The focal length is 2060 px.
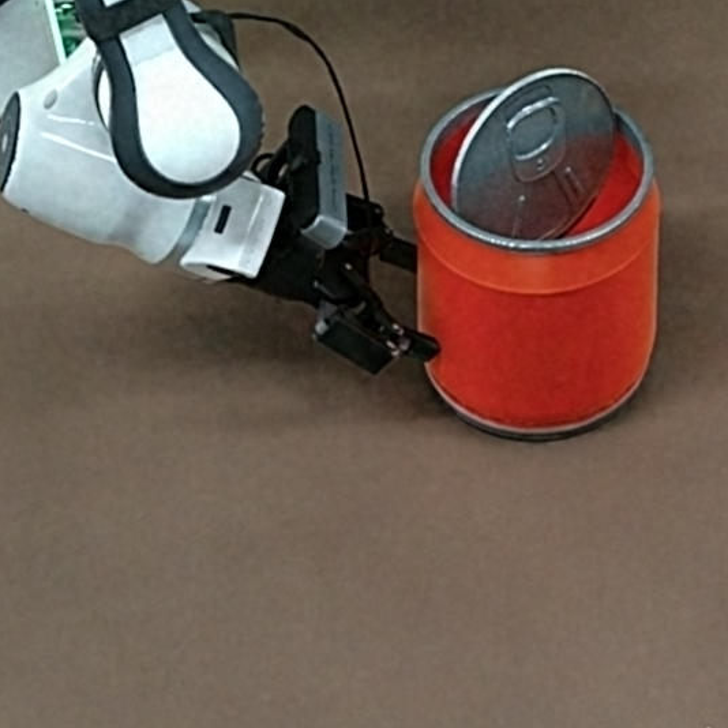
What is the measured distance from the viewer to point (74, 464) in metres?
1.60

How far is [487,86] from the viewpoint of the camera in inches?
72.23

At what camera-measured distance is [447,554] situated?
4.977 ft

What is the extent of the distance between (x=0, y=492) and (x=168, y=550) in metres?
0.14

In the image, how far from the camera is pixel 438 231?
1462 millimetres

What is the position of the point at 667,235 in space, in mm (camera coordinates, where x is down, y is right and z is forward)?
(-108, 253, 1705)

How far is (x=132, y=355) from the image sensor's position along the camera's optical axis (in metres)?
1.66

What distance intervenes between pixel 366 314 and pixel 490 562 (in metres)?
0.20

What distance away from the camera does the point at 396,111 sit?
182.2 cm

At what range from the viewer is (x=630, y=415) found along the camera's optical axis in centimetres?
158.7

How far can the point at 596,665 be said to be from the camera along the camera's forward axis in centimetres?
144.6

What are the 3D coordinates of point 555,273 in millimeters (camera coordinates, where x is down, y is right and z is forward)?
(-64, 134, 1435)

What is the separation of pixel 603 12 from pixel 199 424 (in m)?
0.58
